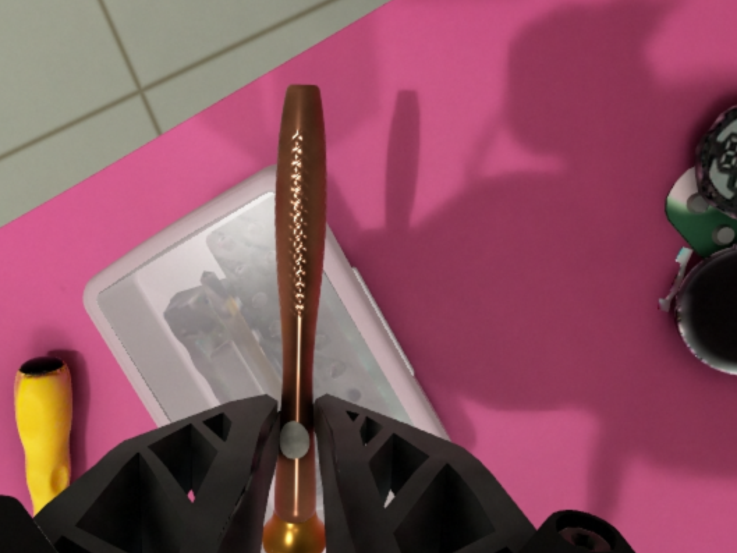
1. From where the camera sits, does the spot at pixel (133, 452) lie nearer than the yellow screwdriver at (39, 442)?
Yes
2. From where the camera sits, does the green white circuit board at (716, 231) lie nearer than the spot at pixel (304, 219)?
No
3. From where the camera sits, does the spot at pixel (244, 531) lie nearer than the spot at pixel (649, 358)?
Yes
